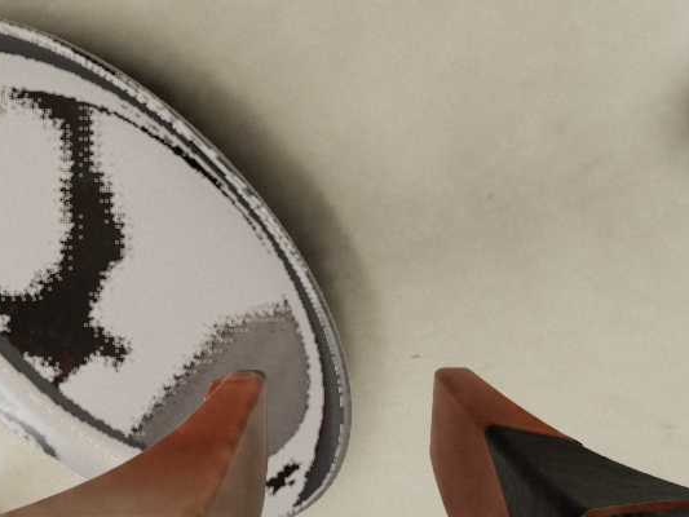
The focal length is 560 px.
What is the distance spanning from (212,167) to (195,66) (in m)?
0.032

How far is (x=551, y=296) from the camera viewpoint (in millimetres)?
170

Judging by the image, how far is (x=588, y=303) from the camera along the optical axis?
0.548 feet

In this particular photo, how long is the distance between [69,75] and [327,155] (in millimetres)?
93

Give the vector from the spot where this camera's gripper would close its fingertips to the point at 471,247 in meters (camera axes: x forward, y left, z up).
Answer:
(0.051, -0.037, 0.035)

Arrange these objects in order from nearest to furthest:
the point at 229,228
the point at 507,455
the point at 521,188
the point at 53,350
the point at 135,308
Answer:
the point at 507,455 < the point at 521,188 < the point at 229,228 < the point at 135,308 < the point at 53,350

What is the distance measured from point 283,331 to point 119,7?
0.124 m

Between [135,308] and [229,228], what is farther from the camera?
[135,308]

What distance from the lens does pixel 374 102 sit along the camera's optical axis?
157mm

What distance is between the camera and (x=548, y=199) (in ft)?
0.507

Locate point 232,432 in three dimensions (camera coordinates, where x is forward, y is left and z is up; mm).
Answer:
(84, 17, -26)

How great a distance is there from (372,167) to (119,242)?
0.116 m

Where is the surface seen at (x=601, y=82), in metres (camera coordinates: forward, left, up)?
(0.135, -0.060, 0.042)

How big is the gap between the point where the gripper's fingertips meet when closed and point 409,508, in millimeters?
157

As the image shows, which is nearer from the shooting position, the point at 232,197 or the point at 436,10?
the point at 436,10

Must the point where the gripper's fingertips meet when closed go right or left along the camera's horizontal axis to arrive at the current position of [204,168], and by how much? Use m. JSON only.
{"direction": "left", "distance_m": 0.048}

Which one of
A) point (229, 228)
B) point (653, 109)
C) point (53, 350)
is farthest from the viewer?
point (53, 350)

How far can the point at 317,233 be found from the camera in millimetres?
188

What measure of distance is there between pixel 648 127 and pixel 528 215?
0.118 feet

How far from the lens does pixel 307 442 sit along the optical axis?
24.4cm

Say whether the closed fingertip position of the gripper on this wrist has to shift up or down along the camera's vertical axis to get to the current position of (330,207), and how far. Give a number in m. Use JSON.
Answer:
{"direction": "up", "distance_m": 0.049}

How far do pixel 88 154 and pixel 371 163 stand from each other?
0.359ft

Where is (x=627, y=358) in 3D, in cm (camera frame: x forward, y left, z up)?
(17.2, -8.5, -3.0)

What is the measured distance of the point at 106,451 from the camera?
12.57 inches

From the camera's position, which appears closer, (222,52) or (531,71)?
(531,71)

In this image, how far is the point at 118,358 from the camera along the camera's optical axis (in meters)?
0.269

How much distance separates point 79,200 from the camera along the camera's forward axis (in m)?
0.219
